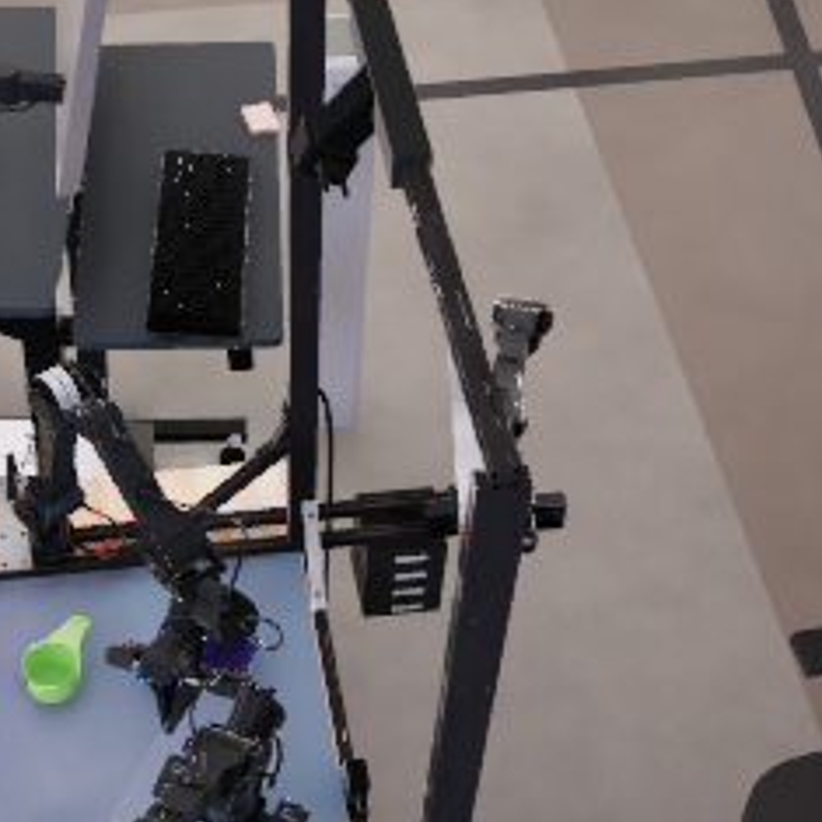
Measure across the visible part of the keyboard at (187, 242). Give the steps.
Physical size ≈ 14.7 cm
Edge pixels: (154, 240), (244, 247)
Apparent size = √((244 - 154)² + (247 - 240)²) = 90 px
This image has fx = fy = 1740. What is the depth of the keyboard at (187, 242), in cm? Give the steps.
Distance = focal length × physical size / apparent size = 1740 × 14.7 / 90 = 284.2 cm
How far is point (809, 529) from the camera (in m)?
3.663
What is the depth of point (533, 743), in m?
3.357
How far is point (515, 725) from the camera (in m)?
3.382
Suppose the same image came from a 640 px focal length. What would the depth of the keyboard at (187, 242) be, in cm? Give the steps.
Distance = focal length × physical size / apparent size = 640 × 14.7 / 90 = 104.5 cm
